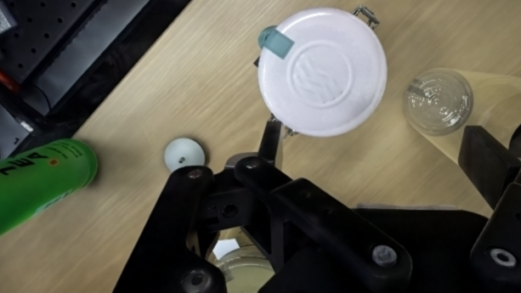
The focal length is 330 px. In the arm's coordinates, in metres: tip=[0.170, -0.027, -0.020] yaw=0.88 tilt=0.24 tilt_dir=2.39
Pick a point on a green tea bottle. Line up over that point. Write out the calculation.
Green tea bottle: at (4, 188)
Where the gripper would land: (350, 107)
Gap right in the image ≈ -0.300 m
Gap up in the image ≈ -0.084 m
Image right, in the arm's axes = (cos(yaw), sin(yaw)) = (cos(0.88), sin(0.88)) = (0.637, 0.771)
Image up, in the arm's axes = (-sin(yaw), cos(yaw)) = (-0.771, 0.637)
Move = gap right · image right + gap up · image up = -0.300 · (0.637, 0.771) + (-0.084) · (-0.771, 0.637) = (-0.126, -0.285) m
Goal = tip + move = (0.170, -0.027) + (-0.126, -0.285) = (0.044, -0.312) m
Length of the move = √((-0.126)² + (-0.285)²) = 0.312 m
Already lined up (within 0.02 m)? 0.312 ≥ 0.02, so no
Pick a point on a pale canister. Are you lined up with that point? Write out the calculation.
Pale canister: at (304, 82)
Where the gripper would land: (350, 107)
Gap right in the image ≈ -0.033 m
Gap up in the image ≈ 0.017 m
Image right, in the arm's axes = (cos(yaw), sin(yaw)) = (cos(0.88), sin(0.88)) = (0.637, 0.771)
Image up, in the arm's axes = (-sin(yaw), cos(yaw)) = (-0.771, 0.637)
Move = gap right · image right + gap up · image up = -0.033 · (0.637, 0.771) + 0.017 · (-0.771, 0.637) = (-0.034, -0.015) m
Goal = tip + move = (0.170, -0.027) + (-0.034, -0.015) = (0.136, -0.042) m
Length of the move = √((-0.034)² + (-0.015)²) = 0.037 m
Lined up (within 0.02 m)? 0.037 ≥ 0.02, so no
